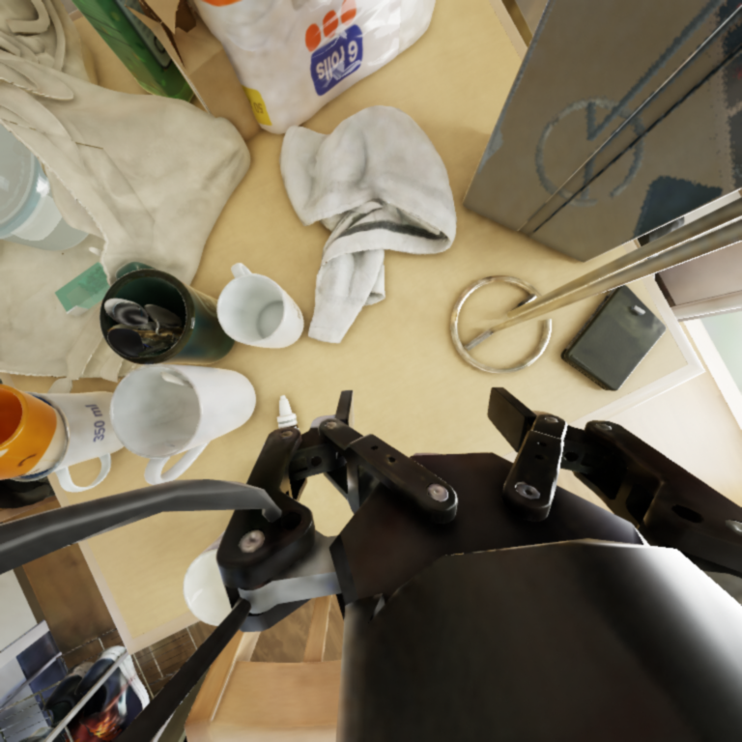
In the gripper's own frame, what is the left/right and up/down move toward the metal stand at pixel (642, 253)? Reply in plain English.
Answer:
14 cm right and 9 cm up in the end effector's frame.
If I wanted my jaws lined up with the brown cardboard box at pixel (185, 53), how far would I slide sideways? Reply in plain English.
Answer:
23 cm left, more or less.
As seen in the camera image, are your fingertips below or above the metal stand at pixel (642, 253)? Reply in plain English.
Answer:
In the camera image, the fingertips are below the metal stand at pixel (642, 253).
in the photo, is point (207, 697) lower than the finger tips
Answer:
Yes.
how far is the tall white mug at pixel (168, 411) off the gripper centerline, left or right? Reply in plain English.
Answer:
27 cm left.
